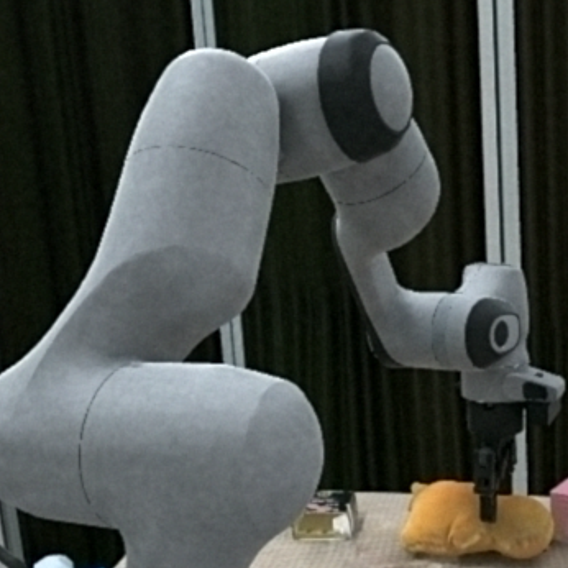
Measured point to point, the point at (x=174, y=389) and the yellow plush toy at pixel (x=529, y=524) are 27.7 inches apart.
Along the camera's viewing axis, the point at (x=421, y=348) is 36.6 inches out.
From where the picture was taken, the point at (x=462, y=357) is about 35.3 inches away.
